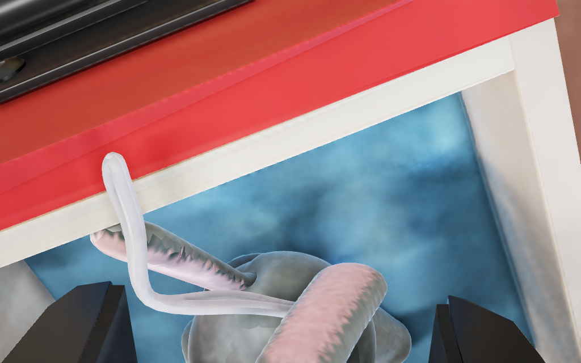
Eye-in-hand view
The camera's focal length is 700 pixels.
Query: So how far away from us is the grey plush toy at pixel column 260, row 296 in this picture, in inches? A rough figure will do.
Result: Roughly 4 inches from the viewpoint.
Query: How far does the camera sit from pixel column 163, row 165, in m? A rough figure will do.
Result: 0.09 metres or so.
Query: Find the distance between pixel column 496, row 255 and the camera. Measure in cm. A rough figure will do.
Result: About 16 centimetres from the camera.
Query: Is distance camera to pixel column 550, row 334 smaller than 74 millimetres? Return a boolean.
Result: False
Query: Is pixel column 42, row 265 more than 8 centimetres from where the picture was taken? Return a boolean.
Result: True
